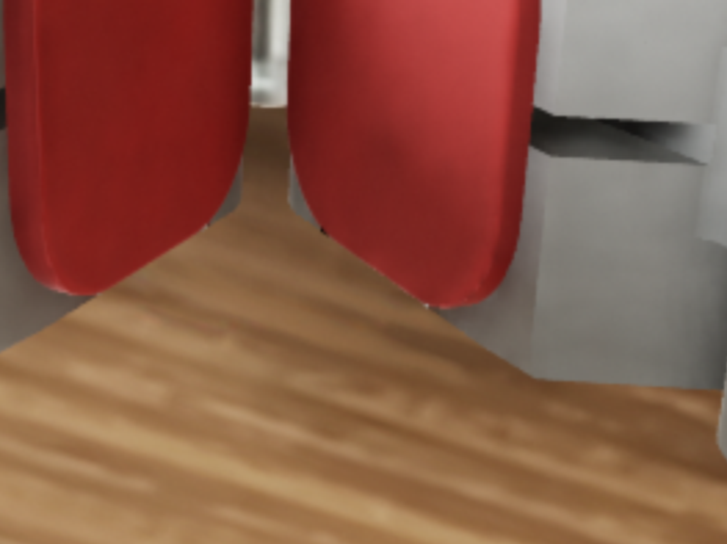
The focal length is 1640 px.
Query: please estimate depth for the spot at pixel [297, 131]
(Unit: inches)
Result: 5.2 inches
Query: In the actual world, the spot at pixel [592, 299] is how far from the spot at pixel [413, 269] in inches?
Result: 0.6 inches
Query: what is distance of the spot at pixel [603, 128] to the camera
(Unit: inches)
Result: 4.4 inches
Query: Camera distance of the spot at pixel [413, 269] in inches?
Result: 4.6 inches
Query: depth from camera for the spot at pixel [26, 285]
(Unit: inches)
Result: 4.4 inches
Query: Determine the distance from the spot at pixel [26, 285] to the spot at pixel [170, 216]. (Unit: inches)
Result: 0.6 inches
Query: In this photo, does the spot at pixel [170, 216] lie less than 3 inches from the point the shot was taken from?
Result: Nope
